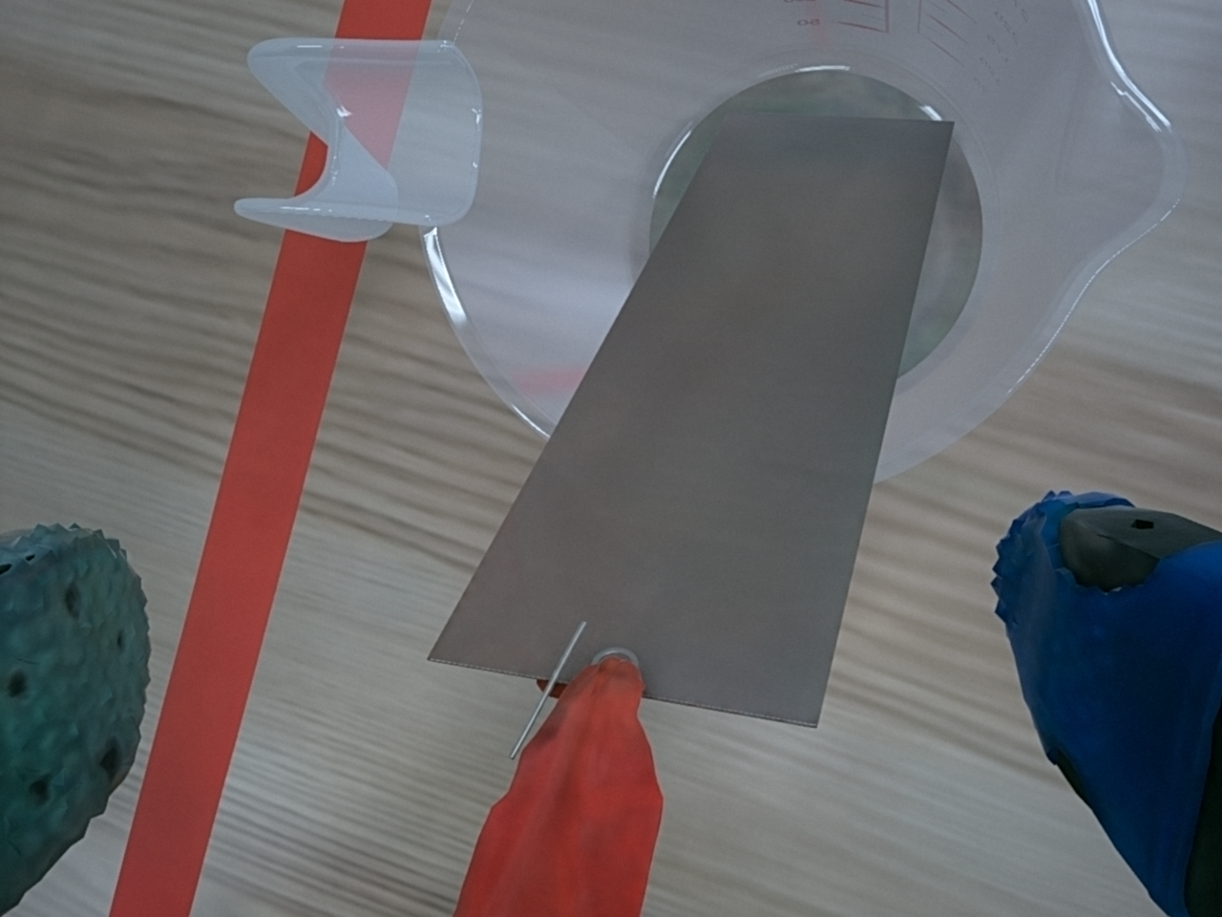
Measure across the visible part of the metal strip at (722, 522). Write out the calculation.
Physical size ~ 4.4 cm
Edges: (527, 478), (857, 554)
Size in pixels = sqrt((857 - 527)**2 + (554 - 478)**2) = 339 px
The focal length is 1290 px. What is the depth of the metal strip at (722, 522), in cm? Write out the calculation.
Distance from the camera = focal length * physical size / size in pixels = 1290 * 4.4 / 339 = 16.7 cm
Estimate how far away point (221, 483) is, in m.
0.29
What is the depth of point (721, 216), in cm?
22.1
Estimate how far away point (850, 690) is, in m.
0.26
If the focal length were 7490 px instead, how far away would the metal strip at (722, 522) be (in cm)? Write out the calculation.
Distance from the camera = focal length * physical size / size in pixels = 7490 * 4.4 / 339 = 97.2 cm
